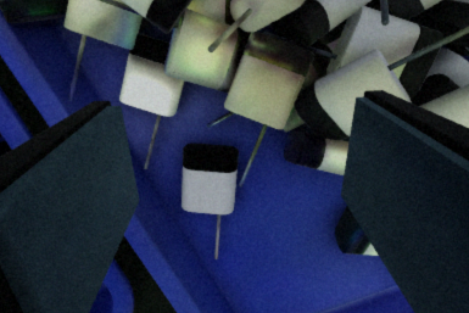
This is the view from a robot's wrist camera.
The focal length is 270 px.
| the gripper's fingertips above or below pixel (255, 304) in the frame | above |
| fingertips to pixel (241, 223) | right by 11 millimetres, down by 123 millimetres, forward by 108 millimetres |
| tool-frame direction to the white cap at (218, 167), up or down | down |
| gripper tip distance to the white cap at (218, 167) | 117 millimetres |
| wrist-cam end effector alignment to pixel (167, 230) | left by 45 millimetres, down by 118 millimetres |
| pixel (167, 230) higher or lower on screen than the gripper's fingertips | lower |
